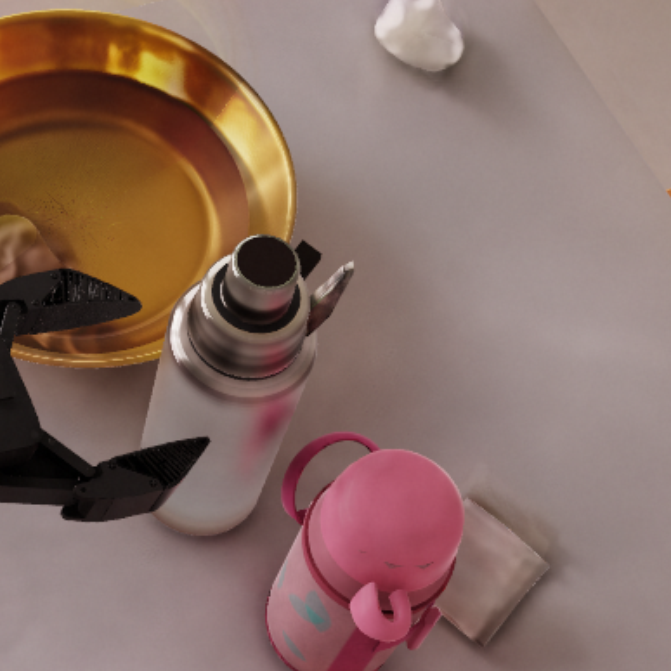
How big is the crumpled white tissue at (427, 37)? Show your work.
Actual span ~ 7.4 cm
Edges: (390, 1), (453, 63)
Span in pixels = sqrt((453 - 390)**2 + (63 - 1)**2) = 88 px
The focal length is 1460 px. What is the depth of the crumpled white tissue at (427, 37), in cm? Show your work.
Depth = focal length * actual span / span in pixels = 1460 * 7.4 / 88 = 122.8 cm
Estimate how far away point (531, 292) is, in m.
1.123
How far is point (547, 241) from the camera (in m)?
1.149
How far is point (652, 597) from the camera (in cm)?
100.2
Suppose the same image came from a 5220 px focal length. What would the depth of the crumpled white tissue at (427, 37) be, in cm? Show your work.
Depth = focal length * actual span / span in pixels = 5220 * 7.4 / 88 = 439.0 cm
